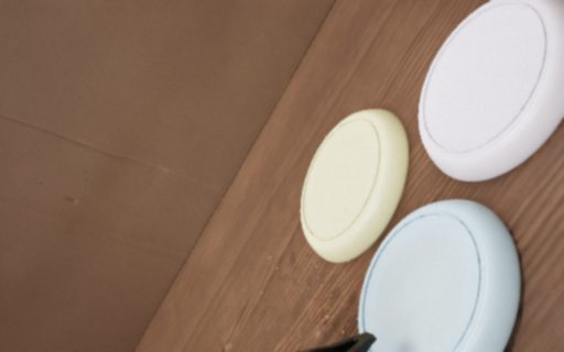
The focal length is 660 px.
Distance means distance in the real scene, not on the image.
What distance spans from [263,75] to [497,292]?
585 mm

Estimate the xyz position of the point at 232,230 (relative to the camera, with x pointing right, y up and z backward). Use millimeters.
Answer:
(-75, -84, -1010)

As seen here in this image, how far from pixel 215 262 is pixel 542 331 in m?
0.626

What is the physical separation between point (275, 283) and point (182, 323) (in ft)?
0.948

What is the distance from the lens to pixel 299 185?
87.2cm

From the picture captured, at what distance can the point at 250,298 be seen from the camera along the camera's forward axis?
0.886m

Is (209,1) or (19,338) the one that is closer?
(209,1)

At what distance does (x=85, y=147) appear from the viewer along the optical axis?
3.242 feet

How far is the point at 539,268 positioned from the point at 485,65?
0.196 meters

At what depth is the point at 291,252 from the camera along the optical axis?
32.72 inches

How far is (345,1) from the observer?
93.4 centimetres

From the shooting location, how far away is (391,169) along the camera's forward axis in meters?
0.674

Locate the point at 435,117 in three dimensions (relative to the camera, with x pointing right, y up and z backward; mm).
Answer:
(147, 56, -629)

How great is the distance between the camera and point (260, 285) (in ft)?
2.866

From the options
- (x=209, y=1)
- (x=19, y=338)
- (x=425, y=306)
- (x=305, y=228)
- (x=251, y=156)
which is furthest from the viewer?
(x=19, y=338)

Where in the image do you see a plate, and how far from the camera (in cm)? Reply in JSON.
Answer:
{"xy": [332, 210], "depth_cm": 73.7}

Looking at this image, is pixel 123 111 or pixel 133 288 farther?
pixel 133 288

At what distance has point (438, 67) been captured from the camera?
0.651 meters
